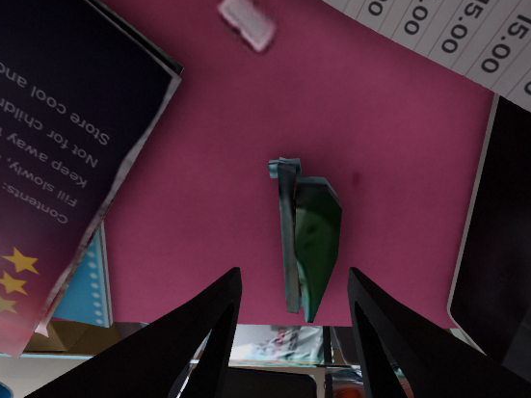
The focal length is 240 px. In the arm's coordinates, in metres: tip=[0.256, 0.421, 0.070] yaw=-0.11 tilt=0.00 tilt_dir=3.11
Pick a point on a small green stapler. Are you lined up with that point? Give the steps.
Small green stapler: at (319, 224)
Spot straight below the gripper: (295, 261)
Offset right in the image ≈ 0.012 m
Offset up in the image ≈ 0.023 m
Image right, in the arm's axes = (cos(yaw), sin(yaw)) = (cos(-0.11), sin(-0.11)) = (0.994, -0.110)
Image up, in the arm's axes = (-sin(yaw), cos(yaw)) = (0.110, 0.994)
Move = offset right × image right + offset up × image up = 0.012 × (0.994, -0.110) + 0.023 × (0.110, 0.994) = (0.014, 0.022) m
Goal = tip + move = (0.256, 0.421) + (0.014, 0.022) = (0.270, 0.443) m
Distance to move = √(0.014² + 0.022²) = 0.026 m
Lined up (within 0.02 m)? 0.026 ≥ 0.02, so no
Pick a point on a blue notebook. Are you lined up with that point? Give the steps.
Blue notebook: at (94, 297)
Spot straight below the gripper: (295, 261)
Offset right in the image ≈ -0.126 m
Offset up in the image ≈ -0.039 m
Image right, in the arm's axes = (cos(yaw), sin(yaw)) = (cos(-0.11), sin(-0.11)) = (0.994, -0.110)
Image up, in the arm's axes = (-sin(yaw), cos(yaw)) = (0.110, 0.994)
Move = offset right × image right + offset up × image up = -0.126 × (0.994, -0.110) + (-0.039) × (0.110, 0.994) = (-0.130, -0.025) m
Goal = tip + move = (0.256, 0.421) + (-0.130, -0.025) = (0.126, 0.396) m
Distance to move = √((-0.130)² + (-0.025)²) = 0.132 m
Lined up (within 0.02 m)? 0.132 ≥ 0.02, so no
